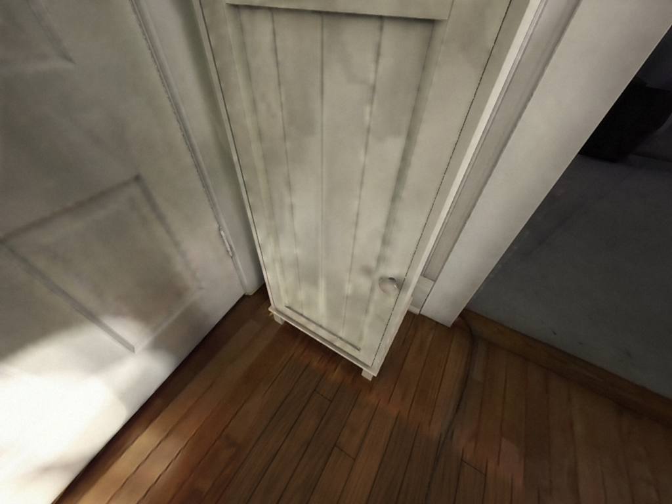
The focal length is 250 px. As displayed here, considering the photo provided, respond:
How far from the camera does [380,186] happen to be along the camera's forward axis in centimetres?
33.7

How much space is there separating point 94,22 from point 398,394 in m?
0.977

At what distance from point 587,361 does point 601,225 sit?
959 mm

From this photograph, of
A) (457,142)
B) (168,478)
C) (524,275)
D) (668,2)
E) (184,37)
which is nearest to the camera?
(457,142)

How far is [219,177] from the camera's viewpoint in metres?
0.625

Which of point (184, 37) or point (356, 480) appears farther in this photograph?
point (356, 480)

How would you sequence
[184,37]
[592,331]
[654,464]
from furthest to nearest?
1. [592,331]
2. [654,464]
3. [184,37]

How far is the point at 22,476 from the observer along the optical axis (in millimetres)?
463

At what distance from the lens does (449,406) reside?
2.300ft

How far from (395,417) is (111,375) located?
0.697 metres

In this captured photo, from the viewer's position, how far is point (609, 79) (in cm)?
36.8

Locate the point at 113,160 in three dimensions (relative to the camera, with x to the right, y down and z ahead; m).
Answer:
(-0.385, -0.158, 0.429)

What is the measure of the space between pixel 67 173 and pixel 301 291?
0.475 meters

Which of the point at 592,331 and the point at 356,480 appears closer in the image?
the point at 356,480

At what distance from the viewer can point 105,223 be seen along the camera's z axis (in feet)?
1.490

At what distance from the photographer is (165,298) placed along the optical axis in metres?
0.623

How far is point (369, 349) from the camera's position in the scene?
62.4 cm

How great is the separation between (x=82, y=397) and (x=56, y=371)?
0.334ft

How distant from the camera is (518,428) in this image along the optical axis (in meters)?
0.673

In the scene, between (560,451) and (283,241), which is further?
(560,451)

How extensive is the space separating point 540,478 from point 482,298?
0.527m

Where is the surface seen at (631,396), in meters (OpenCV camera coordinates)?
(0.879, 0.430, 0.738)

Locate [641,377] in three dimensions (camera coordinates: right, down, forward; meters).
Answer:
(0.967, 0.396, 0.785)
